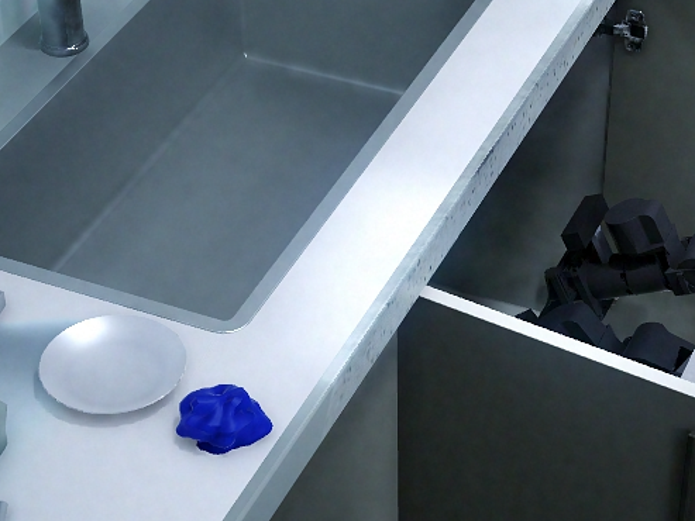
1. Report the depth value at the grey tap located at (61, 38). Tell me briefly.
About 2.25 meters.
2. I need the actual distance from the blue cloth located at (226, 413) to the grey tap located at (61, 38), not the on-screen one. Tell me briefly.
Roughly 0.66 meters.
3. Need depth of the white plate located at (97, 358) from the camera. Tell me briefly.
1.86 meters or so.
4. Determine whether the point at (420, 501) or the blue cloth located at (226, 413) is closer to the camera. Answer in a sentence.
It's the blue cloth located at (226, 413).
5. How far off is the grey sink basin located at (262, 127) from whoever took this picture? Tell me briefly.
About 2.51 meters from the camera.
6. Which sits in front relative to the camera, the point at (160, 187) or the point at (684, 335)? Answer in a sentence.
That's the point at (160, 187).
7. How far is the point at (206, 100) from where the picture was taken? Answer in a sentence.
The depth is 2.55 meters.
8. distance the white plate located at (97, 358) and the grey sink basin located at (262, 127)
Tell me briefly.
0.71 meters
